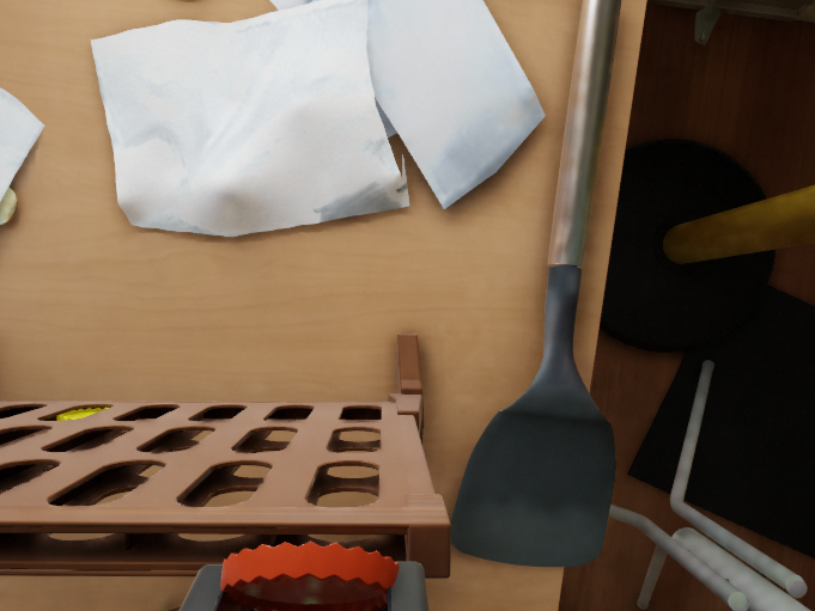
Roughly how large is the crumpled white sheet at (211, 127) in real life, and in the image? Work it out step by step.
Physical size ≈ 15.2 cm
Opposite edges: (112, 145), (374, 99)
Apparent size = √((374 - 112)² + (145 - 99)²) = 266 px
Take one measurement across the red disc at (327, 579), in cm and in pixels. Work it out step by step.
Physical size ≈ 3.0 cm
Opposite edges: (221, 575), (393, 583)
Apparent size = √((393 - 221)² + (583 - 575)²) = 172 px
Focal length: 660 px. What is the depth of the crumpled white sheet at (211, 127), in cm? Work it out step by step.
Depth = focal length × physical size / apparent size = 660 × 15.2 / 266 = 37.7 cm
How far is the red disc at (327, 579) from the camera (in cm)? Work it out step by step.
Depth = focal length × physical size / apparent size = 660 × 3.0 / 172 = 11.5 cm
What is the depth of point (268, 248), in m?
0.39
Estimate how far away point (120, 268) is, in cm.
39.4
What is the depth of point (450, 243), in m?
0.39
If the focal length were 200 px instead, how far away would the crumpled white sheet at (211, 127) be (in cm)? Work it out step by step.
Depth = focal length × physical size / apparent size = 200 × 15.2 / 266 = 11.4 cm
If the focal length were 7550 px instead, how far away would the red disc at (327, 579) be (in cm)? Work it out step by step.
Depth = focal length × physical size / apparent size = 7550 × 3.0 / 172 = 131.7 cm
